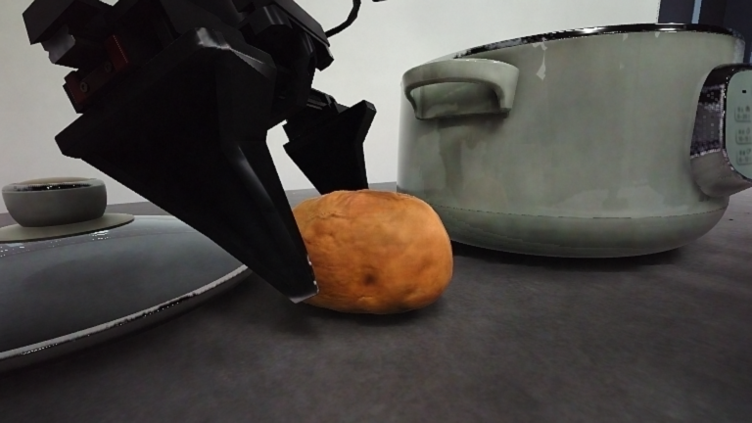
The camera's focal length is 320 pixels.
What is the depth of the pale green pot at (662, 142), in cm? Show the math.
Physical size: about 12.6 cm
Edges: (574, 29), (574, 257)
Apparent size = 257 - 29 = 228 px
Depth = focal length * physical size / apparent size = 320 * 12.6 / 228 = 17.7 cm
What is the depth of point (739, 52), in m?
0.182
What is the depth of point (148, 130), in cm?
9.7
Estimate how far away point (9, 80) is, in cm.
44.6
